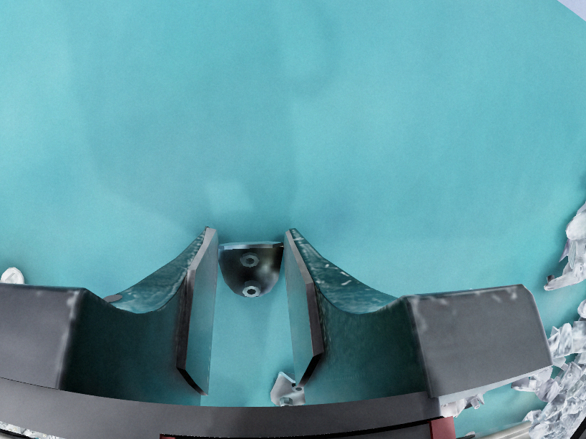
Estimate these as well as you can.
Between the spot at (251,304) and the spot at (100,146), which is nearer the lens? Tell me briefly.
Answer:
The spot at (100,146).
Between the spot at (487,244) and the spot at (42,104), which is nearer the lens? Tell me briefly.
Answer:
The spot at (42,104).
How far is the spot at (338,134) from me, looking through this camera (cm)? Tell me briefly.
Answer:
It's 14.3 cm away.
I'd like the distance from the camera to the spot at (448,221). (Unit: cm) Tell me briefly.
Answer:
Close to 16.4 cm.
